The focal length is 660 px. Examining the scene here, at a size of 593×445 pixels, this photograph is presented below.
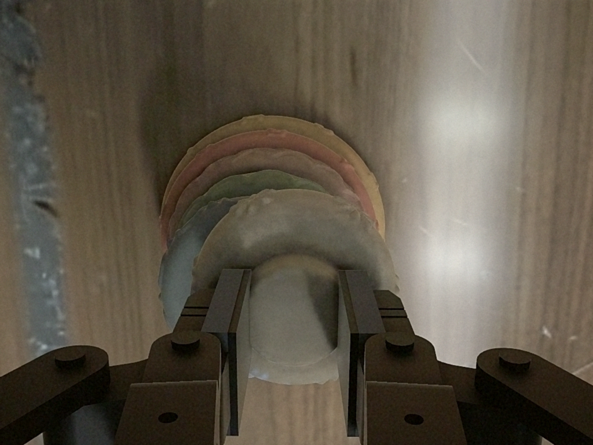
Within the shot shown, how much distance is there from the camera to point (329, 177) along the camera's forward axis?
0.23 m

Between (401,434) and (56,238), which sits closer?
(401,434)

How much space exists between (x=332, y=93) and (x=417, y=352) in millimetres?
174

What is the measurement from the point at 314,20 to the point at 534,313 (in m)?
0.16

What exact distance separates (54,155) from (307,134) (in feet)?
0.36

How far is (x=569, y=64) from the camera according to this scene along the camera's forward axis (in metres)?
0.26

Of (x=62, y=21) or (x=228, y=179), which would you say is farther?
(x=62, y=21)

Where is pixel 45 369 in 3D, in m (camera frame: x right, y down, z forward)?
(-0.040, 0.024, 0.106)

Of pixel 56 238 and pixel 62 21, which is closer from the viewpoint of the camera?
pixel 62 21

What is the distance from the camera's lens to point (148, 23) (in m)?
0.26

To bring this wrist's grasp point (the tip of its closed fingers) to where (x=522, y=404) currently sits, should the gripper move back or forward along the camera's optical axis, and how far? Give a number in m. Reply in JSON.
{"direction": "back", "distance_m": 0.054}

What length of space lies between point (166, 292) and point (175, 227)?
37 millimetres

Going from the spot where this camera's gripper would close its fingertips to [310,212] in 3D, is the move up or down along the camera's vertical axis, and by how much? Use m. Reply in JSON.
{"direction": "up", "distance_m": 0.025}

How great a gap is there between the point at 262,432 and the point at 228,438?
17mm

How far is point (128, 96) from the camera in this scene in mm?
272

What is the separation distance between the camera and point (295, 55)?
0.27m

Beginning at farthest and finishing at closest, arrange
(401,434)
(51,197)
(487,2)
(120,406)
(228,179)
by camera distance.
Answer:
(51,197) > (487,2) > (228,179) > (120,406) > (401,434)

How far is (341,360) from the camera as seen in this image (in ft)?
0.46

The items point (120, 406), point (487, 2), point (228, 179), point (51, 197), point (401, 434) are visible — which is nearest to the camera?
point (401, 434)

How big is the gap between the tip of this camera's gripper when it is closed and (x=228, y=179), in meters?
0.08

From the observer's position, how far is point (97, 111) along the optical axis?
0.899 ft

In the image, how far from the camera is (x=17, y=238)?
0.953 ft

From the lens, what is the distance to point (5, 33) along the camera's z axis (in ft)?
0.87

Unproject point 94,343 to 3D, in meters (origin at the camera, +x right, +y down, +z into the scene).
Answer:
(-0.093, 0.056, 0.304)

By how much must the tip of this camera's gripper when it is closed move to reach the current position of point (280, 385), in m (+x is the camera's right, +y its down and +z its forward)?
(-0.007, 0.053, 0.154)

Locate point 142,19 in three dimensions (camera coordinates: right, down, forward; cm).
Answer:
(-6.1, -8.1, 26.3)

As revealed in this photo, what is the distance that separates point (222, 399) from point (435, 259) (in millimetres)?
188
